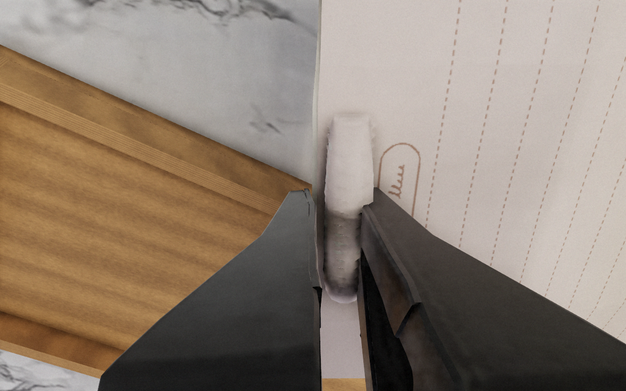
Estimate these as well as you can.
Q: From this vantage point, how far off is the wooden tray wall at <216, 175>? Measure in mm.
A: 227 millimetres
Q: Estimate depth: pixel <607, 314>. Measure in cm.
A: 15.1 centimetres
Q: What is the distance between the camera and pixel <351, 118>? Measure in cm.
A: 10.8 centimetres
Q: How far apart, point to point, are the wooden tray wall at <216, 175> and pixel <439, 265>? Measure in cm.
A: 16.4 centimetres
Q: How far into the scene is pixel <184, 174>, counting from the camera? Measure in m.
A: 0.226 metres
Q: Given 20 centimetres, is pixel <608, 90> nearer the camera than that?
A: yes
